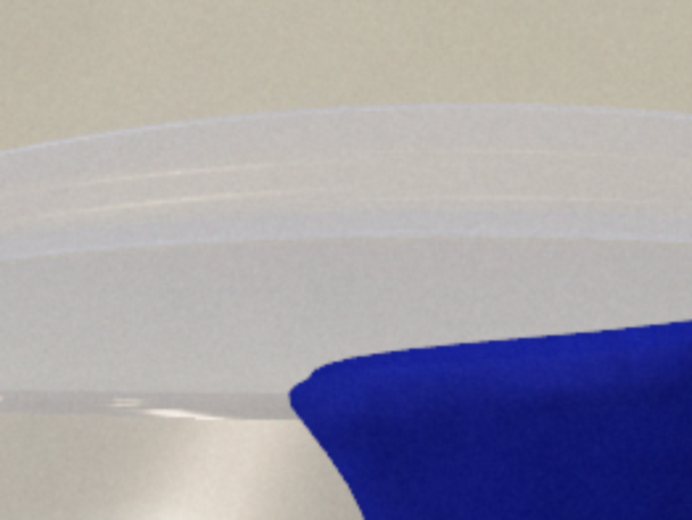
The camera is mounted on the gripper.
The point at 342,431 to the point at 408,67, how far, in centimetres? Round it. 10 centimetres
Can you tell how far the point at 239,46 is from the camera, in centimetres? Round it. 16 centimetres
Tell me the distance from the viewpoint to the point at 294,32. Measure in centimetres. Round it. 15 centimetres
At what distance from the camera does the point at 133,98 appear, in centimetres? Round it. 16 centimetres
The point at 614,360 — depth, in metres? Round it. 0.05 metres
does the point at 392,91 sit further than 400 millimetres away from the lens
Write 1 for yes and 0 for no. 0
